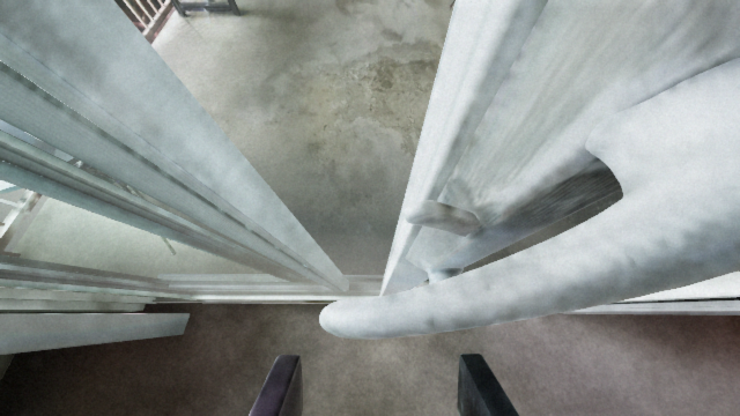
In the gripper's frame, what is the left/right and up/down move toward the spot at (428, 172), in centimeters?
right 1.8 centimeters and up 7.1 centimeters
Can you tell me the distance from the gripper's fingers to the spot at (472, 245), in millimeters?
64 millimeters
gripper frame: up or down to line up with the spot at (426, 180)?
up
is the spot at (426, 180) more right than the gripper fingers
yes
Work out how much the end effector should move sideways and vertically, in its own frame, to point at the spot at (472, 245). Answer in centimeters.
right 4.3 centimeters and up 3.9 centimeters
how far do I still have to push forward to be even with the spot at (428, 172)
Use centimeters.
1.3 centimeters
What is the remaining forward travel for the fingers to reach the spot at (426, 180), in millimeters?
16 millimeters
